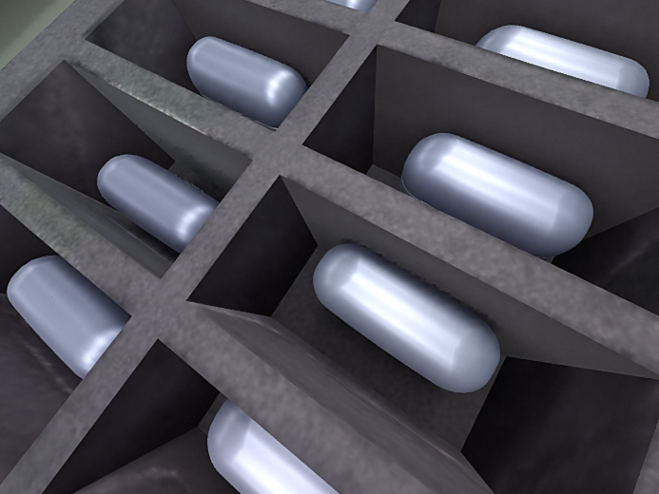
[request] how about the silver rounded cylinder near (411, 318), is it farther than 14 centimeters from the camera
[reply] no
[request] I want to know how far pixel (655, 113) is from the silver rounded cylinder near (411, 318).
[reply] Looks like 7.5 centimeters.
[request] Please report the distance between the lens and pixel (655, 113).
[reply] The depth is 6.6 centimeters.
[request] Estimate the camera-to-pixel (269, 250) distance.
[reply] Roughly 9.1 centimeters from the viewpoint.
